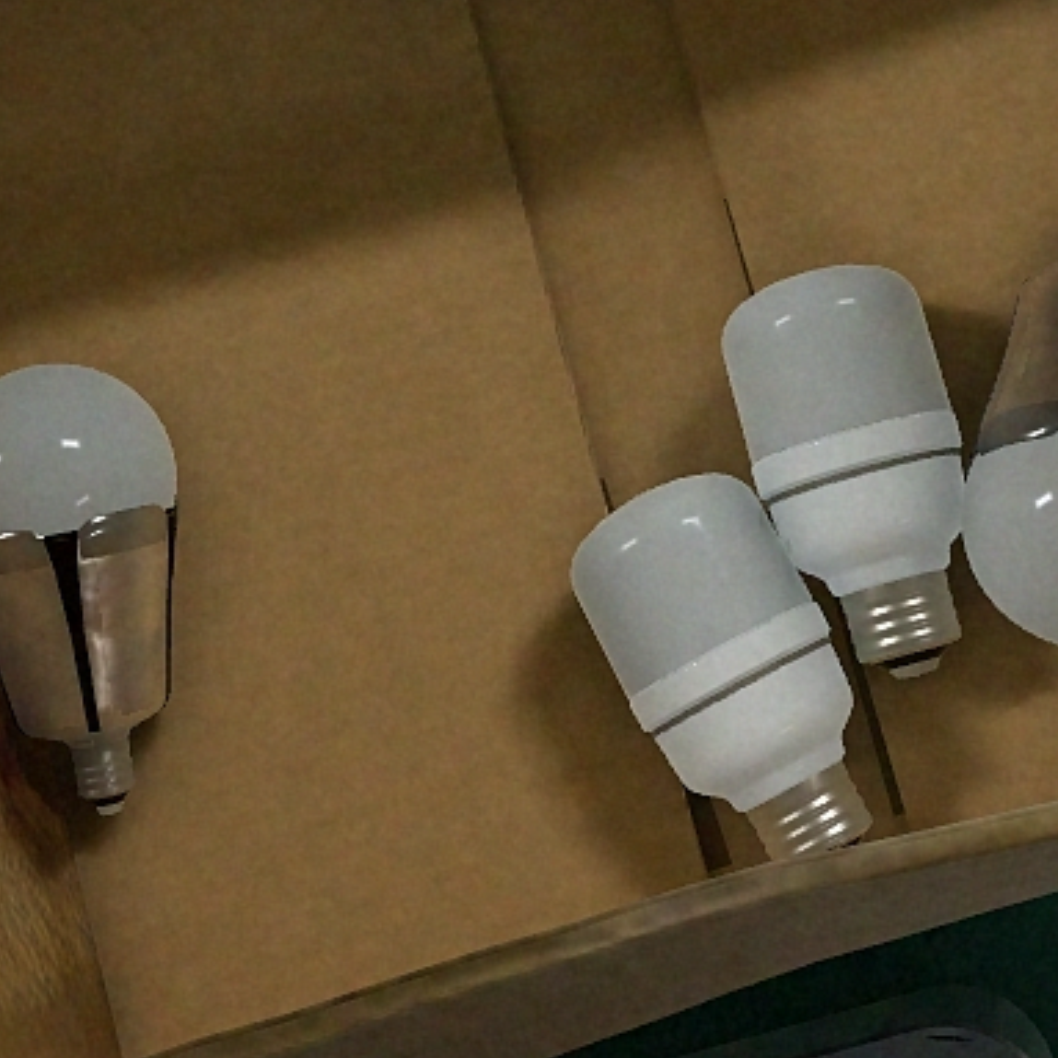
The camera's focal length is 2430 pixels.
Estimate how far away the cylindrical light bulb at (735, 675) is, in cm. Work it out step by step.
True size ≈ 4.8 cm
Endpoints: (640, 723), (828, 630)
Apparent size = sqrt((828 - 640)^2 + (723 - 630)^2) = 210 px
Depth = focal length * true size / apparent size = 2430 * 4.8 / 210 = 55.5 cm
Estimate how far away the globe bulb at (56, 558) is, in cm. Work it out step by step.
True size ≈ 9.0 cm
Endpoints: (56, 365), (56, 740)
Apparent size = 740 - 365 = 375 px
Depth = focal length * true size / apparent size = 2430 * 9.0 / 375 = 58.3 cm
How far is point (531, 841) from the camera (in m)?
0.593
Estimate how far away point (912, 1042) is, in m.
1.052
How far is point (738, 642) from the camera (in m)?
0.550
